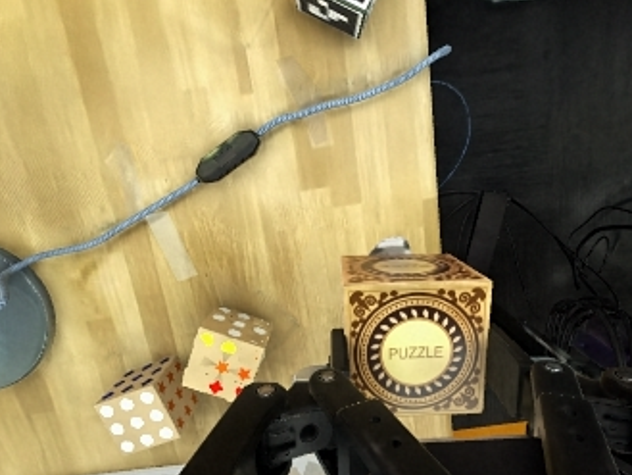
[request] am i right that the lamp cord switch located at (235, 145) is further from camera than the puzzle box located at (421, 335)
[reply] Yes.
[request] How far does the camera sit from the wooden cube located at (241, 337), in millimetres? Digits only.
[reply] 318
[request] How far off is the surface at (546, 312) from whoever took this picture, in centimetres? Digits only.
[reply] 111
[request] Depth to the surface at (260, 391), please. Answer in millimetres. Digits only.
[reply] 109
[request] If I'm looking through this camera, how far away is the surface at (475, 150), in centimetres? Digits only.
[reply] 104
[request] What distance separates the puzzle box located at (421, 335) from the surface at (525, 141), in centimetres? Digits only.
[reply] 107
